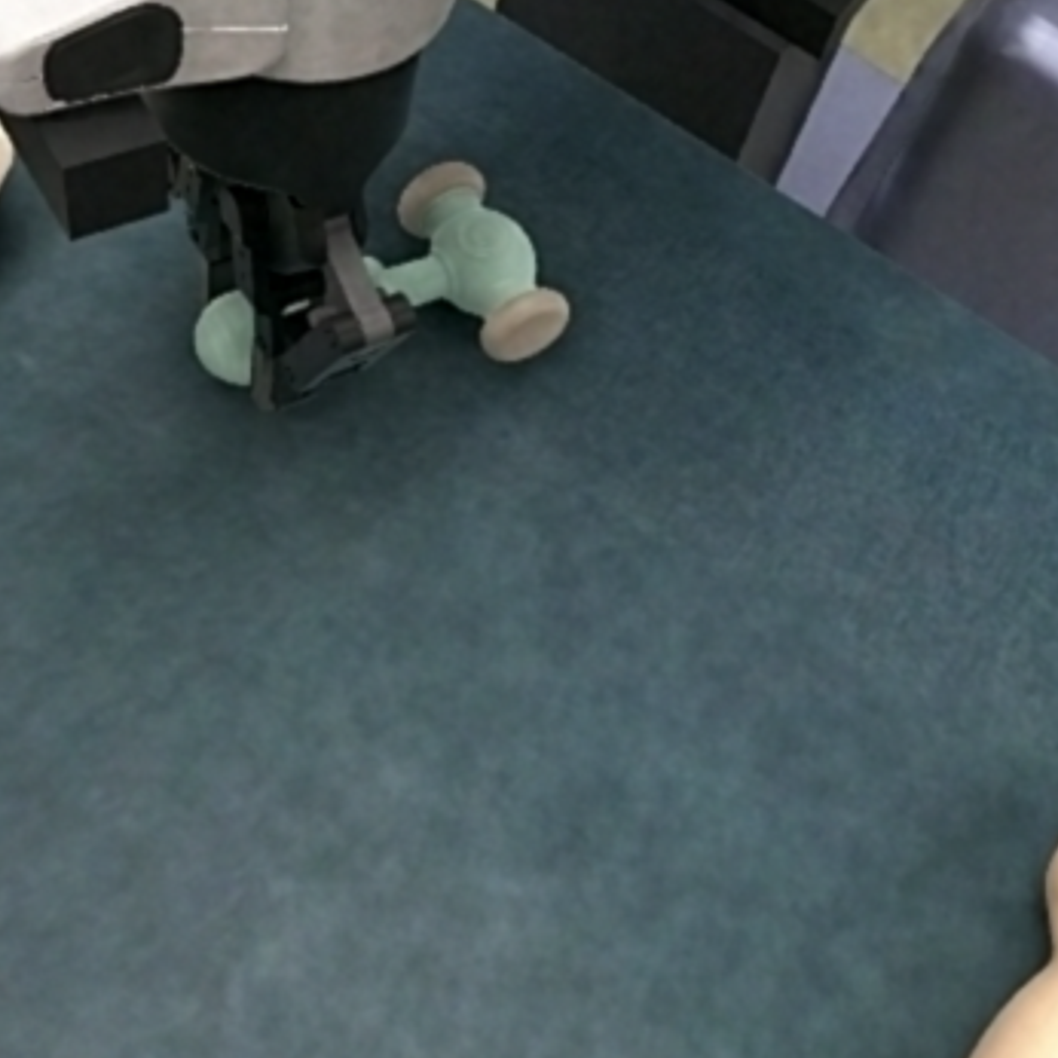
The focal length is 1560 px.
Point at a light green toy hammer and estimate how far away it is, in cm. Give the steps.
Pixel: (524, 313)
Edge pixels: (397, 210), (568, 315)
Span in pixels = sqrt((568 - 397)**2 + (315 - 210)**2) = 201 px
Real span ~ 7.5 cm
Depth = focal length * real span / span in pixels = 1560 * 7.5 / 201 = 58.2 cm
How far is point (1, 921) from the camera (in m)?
0.445
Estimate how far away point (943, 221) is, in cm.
80.2
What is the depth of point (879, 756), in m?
0.545
